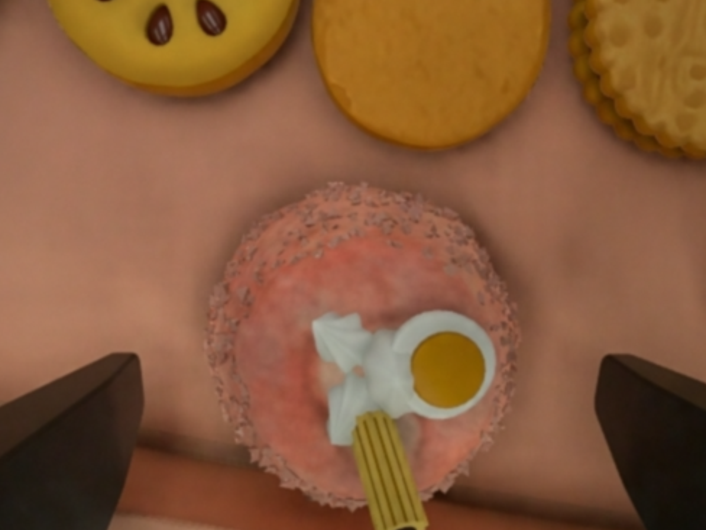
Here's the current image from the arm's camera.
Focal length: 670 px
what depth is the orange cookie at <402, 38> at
119 mm
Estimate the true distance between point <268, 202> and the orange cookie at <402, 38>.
38 mm
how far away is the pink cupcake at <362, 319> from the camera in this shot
99 mm
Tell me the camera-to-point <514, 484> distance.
135 mm
